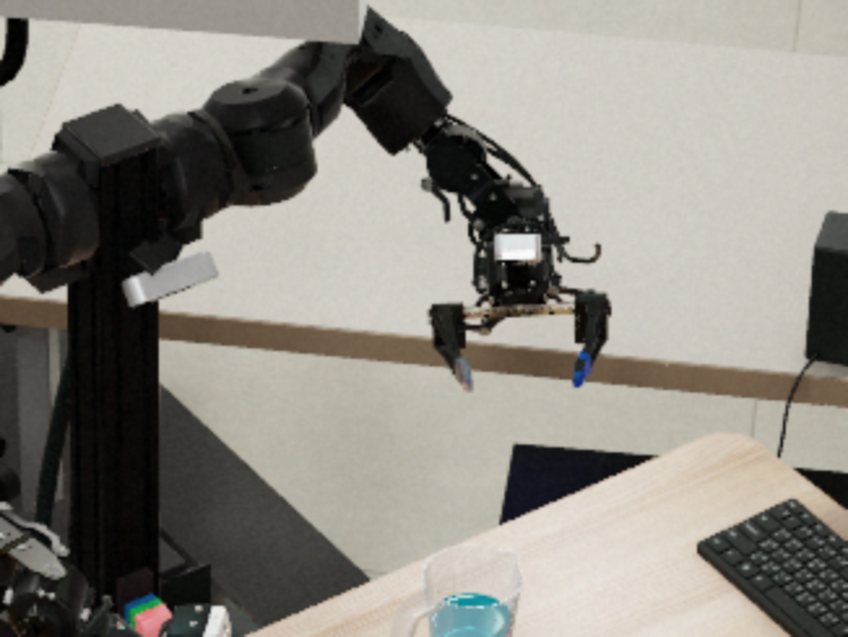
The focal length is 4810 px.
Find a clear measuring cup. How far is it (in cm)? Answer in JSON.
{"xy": [474, 586], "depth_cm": 445.6}
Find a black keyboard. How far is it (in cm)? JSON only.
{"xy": [807, 575], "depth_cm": 450.4}
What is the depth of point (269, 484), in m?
5.876
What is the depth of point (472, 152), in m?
4.458
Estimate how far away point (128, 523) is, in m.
4.399
